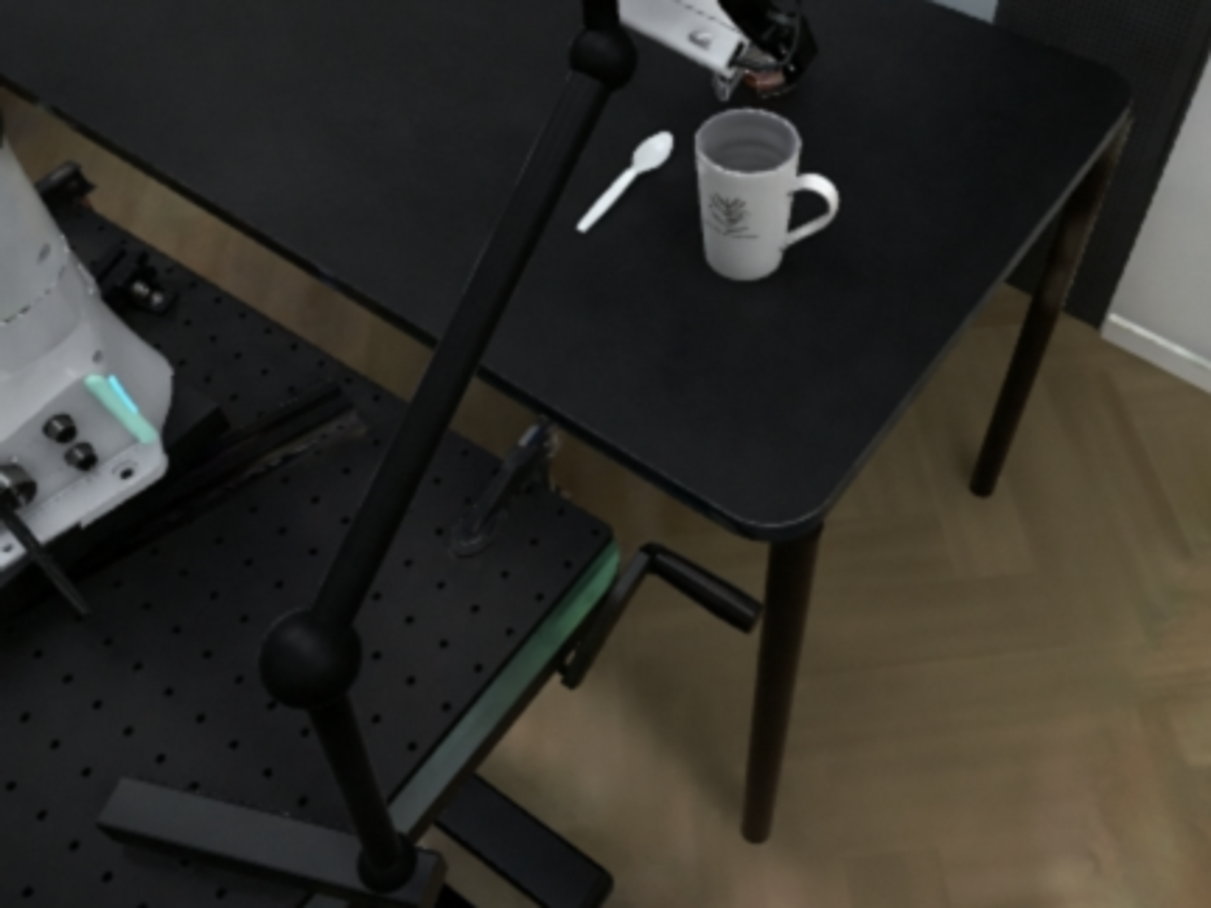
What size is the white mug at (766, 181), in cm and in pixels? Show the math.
Actual span ≈ 13.8 cm
Edges: (760, 109), (775, 268)
Span in pixels = √((775 - 760)² + (268 - 109)²) = 160 px
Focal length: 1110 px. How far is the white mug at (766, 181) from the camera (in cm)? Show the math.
Distance = focal length × actual span / span in pixels = 1110 × 13.8 / 160 = 95.7 cm
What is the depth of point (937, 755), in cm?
146.3
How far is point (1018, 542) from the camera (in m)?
1.672
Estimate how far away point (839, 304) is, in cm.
96.1
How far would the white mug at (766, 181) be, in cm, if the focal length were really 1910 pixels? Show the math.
Distance = focal length × actual span / span in pixels = 1910 × 13.8 / 160 = 164.7 cm
